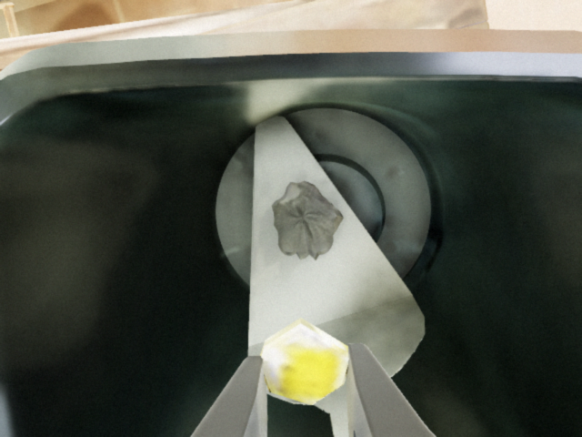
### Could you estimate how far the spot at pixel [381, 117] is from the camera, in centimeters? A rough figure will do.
Roughly 26cm from the viewpoint.

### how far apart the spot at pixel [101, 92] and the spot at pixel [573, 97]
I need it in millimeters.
Close to 105mm.

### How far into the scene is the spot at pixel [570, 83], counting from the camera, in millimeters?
131mm or so.

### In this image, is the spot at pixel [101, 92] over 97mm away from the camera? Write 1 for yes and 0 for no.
1

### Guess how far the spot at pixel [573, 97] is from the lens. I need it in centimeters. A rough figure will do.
Roughly 14cm.

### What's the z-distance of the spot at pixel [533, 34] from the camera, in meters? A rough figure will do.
Somewhere near 0.14m.

